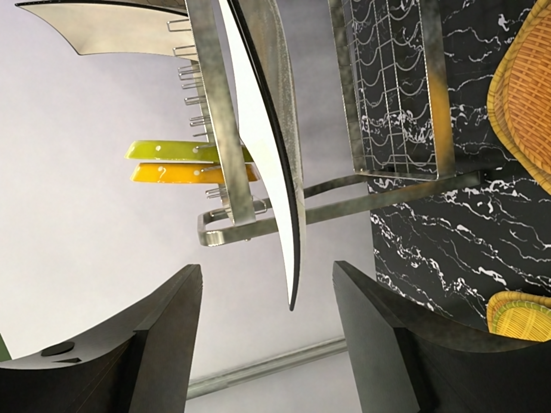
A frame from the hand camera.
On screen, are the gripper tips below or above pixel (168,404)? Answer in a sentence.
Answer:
The gripper tips appear above pixel (168,404) in the photo.
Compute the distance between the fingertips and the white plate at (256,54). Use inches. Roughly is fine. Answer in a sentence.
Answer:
From the end effector fingertips to the white plate at (256,54) it is 3 in.
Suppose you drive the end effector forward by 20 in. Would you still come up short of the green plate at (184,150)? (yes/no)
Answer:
no
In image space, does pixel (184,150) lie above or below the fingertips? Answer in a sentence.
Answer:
In the shot, pixel (184,150) is above the fingertips.
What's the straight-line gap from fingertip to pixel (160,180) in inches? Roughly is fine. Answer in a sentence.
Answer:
The distance from the fingertips to pixel (160,180) is 14 in.
